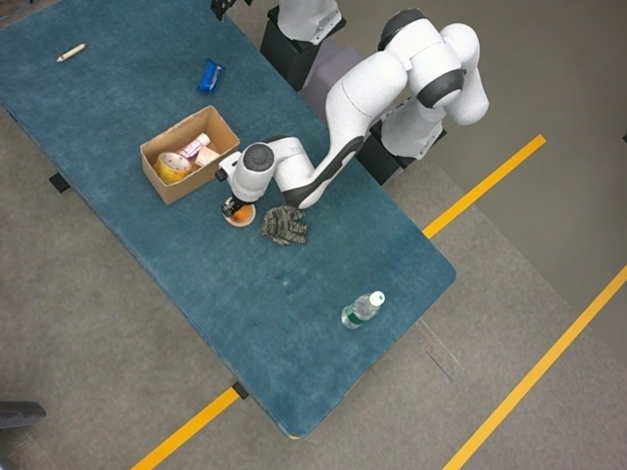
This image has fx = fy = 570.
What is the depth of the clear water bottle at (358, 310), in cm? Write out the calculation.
True size ≈ 6.1 cm
Edges: (352, 301), (366, 320)
Size in pixels = √((366 − 352)² + (320 − 301)²) = 24 px
Distance from the camera = focal length × true size ÷ size in pixels = 570 × 6.1 ÷ 24 = 144.9 cm
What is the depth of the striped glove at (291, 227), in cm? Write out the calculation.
True size ≈ 13.9 cm
Edges: (263, 219), (309, 232)
Size in pixels = √((309 − 263)² + (232 − 219)²) = 48 px
Distance from the camera = focal length × true size ÷ size in pixels = 570 × 13.9 ÷ 48 = 165.1 cm
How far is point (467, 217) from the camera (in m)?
2.696
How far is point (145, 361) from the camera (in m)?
2.150
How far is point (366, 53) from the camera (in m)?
2.831
